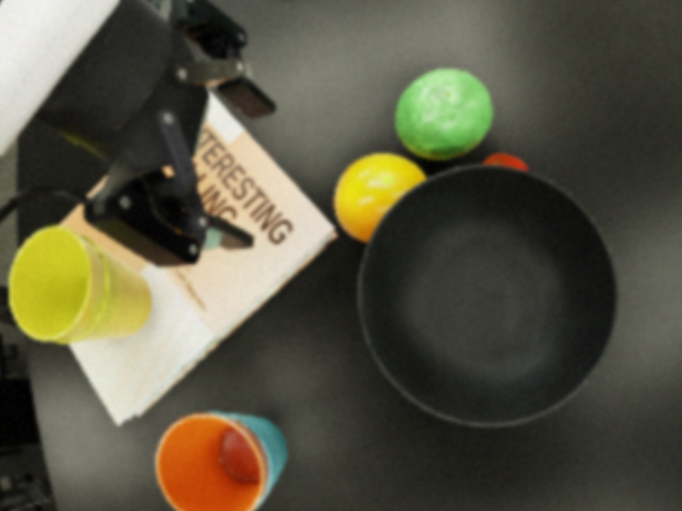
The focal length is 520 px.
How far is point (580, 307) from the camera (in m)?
0.34
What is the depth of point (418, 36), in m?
0.47
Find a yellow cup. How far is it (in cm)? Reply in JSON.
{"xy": [56, 289], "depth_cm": 34.5}
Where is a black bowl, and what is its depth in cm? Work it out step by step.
Position in the image: (516, 285)
Endpoints: (487, 164), (487, 426)
Apparent size = 426 - 164 = 262 px
Physical size ~ 17.3 cm
Depth = focal length * physical size / apparent size = 520 * 17.3 / 262 = 34.3 cm
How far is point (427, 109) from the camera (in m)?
0.38
